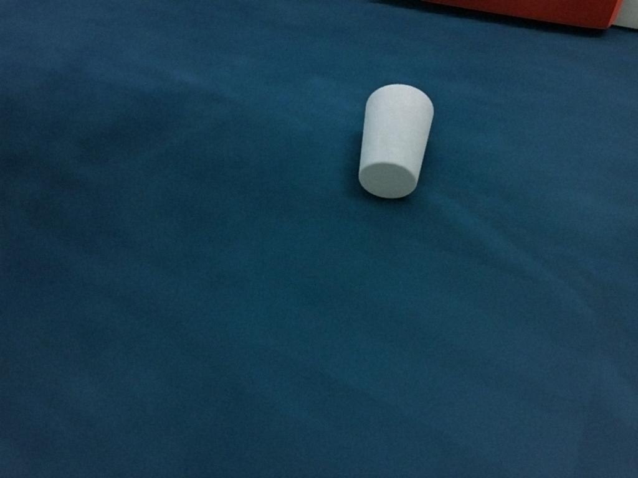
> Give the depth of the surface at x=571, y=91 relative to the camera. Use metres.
around 0.174 metres
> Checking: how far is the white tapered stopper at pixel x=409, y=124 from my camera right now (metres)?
around 0.145 metres
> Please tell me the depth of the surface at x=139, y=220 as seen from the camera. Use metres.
around 0.153 metres
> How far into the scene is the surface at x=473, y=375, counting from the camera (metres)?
around 0.118 metres
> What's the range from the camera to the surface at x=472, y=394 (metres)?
around 0.116 metres
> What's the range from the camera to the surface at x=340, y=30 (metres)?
around 0.205 metres
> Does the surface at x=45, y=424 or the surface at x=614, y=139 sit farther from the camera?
the surface at x=614, y=139
